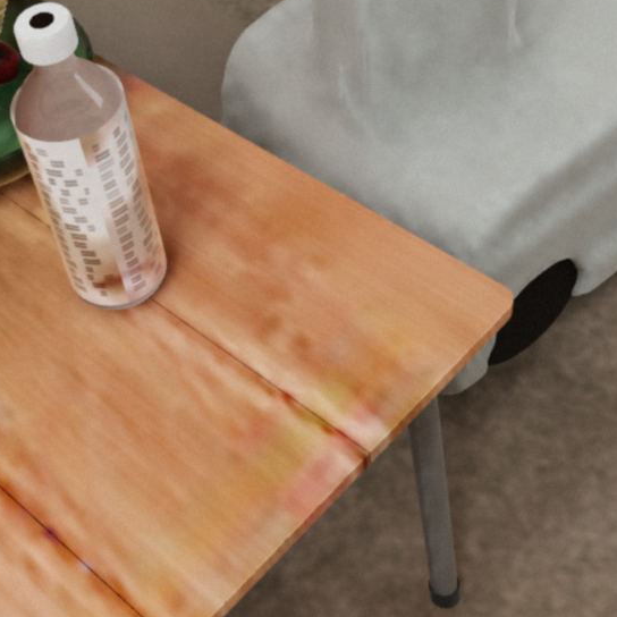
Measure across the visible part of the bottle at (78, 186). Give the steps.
Actual size ≈ 6.4 cm
Endpoints: (40, 199), (142, 165)
Apparent size = sqrt((142 - 40)^2 + (199 - 165)^2) = 108 px
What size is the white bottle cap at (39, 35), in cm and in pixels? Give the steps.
Actual size ≈ 3.1 cm
Endpoints: (18, 43), (73, 24)
Apparent size = sqrt((73 - 18)^2 + (43 - 24)^2) = 58 px
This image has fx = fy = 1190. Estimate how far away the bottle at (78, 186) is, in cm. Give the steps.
Distance from the camera = focal length * actual size / apparent size = 1190 * 6.4 / 108 = 70.5 cm
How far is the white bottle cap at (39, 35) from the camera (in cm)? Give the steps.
Distance from the camera = focal length * actual size / apparent size = 1190 * 3.1 / 58 = 63.6 cm
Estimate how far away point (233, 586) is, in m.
0.648
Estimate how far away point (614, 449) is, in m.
1.155
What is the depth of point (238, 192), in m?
0.825
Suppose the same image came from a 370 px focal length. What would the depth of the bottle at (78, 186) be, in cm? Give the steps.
Distance from the camera = focal length * actual size / apparent size = 370 * 6.4 / 108 = 21.9 cm
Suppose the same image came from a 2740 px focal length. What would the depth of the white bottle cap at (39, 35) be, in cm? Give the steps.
Distance from the camera = focal length * actual size / apparent size = 2740 * 3.1 / 58 = 146.4 cm
